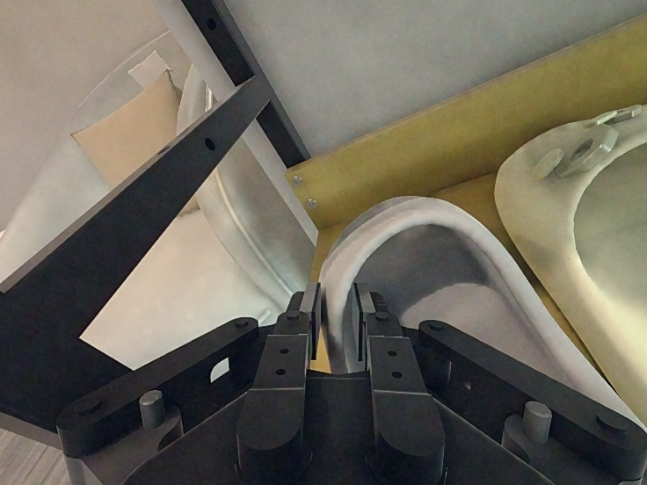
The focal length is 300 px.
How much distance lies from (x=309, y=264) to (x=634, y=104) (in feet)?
1.581

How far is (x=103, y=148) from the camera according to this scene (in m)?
0.824

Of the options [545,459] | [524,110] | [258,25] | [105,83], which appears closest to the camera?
[545,459]

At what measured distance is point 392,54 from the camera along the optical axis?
11.17 inches

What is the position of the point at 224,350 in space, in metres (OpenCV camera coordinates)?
(-0.031, 0.034, 0.096)

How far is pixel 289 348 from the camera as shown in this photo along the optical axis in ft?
0.281

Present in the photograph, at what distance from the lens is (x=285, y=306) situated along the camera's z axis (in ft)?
1.807

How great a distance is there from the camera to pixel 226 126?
0.684 feet

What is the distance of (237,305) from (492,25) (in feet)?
1.570

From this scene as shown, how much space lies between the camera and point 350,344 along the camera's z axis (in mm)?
169

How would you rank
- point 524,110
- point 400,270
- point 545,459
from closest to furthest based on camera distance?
1. point 545,459
2. point 400,270
3. point 524,110

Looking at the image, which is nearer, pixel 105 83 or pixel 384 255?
pixel 384 255

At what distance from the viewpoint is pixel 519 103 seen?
9.87 inches

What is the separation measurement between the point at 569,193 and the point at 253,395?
7.01 inches

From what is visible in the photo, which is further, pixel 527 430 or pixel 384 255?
pixel 384 255

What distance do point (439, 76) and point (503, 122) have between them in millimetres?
77

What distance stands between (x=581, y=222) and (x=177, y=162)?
23.4 cm

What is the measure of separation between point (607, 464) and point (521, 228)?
0.530 feet

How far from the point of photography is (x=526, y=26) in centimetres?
25.9

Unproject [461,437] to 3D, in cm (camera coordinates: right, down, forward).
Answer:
(2.9, 4.1, 6.4)

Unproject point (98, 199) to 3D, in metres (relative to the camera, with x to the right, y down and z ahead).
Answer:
(-0.722, -0.136, 0.963)

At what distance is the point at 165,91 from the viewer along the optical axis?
757 mm

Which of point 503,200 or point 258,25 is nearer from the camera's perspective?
point 503,200
